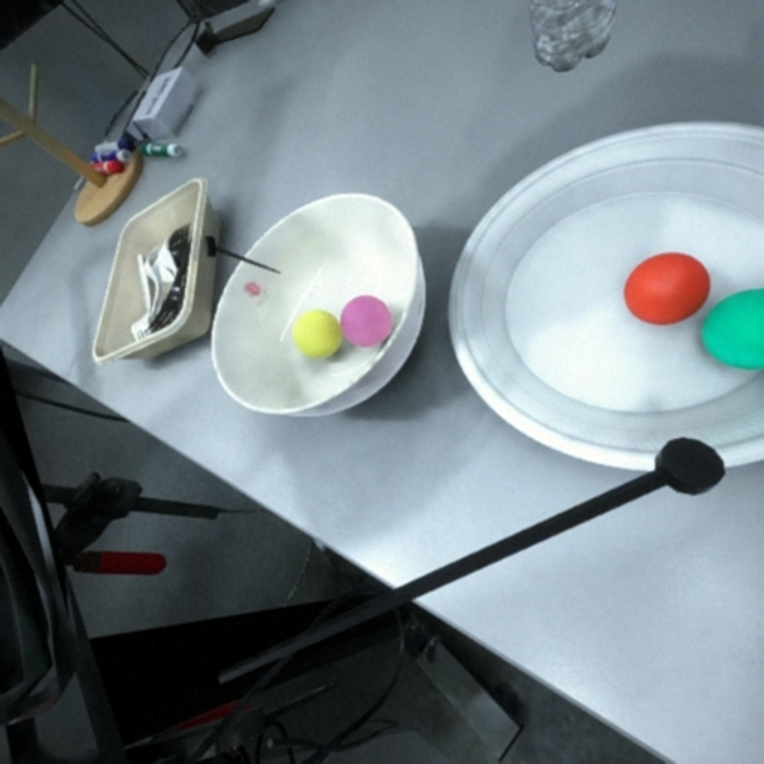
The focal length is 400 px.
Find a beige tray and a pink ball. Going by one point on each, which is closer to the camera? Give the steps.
Beige tray: at (191, 317), depth ≈ 41.1 cm
Pink ball: at (369, 312), depth ≈ 29.4 cm
Compare the depths: 29.4 < 41.1
Closer: pink ball
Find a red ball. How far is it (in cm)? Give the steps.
Location: (670, 285)
Edge pixels: (667, 252), (667, 324)
Span in the image = 324 - 252 = 72 px
Actual span ≈ 3.9 cm
Distance = focal length × actual span / span in the image = 400 × 3.9 / 72 = 21.7 cm
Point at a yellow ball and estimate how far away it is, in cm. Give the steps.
Location: (318, 336)
Edge pixels: (317, 309), (317, 357)
Span in the image = 357 - 309 = 48 px
Actual span ≈ 3.8 cm
Distance = focal length × actual span / span in the image = 400 × 3.8 / 48 = 31.7 cm
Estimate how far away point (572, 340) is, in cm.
26.0
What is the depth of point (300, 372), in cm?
34.3
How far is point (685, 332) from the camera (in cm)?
23.3
